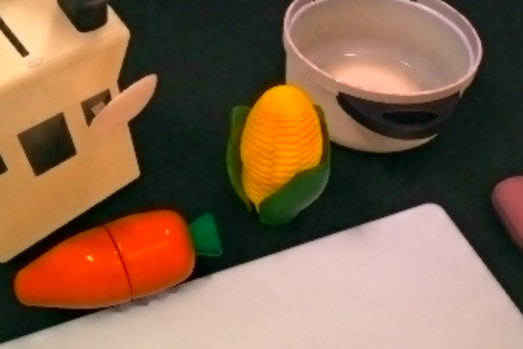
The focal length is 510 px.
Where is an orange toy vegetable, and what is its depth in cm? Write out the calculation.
Location: (144, 267)
Edge pixels: (104, 224), (127, 300)
Size in pixels = √((127 - 104)² + (300 - 224)²) = 79 px
True size ≈ 3.3 cm
Depth = focal length · true size / size in pixels = 510 · 3.3 / 79 = 21.3 cm
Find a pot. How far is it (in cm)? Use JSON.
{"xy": [403, 48], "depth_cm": 35.4}
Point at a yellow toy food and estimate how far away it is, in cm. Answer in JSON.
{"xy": [280, 176], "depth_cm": 22.0}
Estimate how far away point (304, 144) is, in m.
0.21
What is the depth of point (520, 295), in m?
0.24
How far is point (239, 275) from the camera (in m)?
0.23
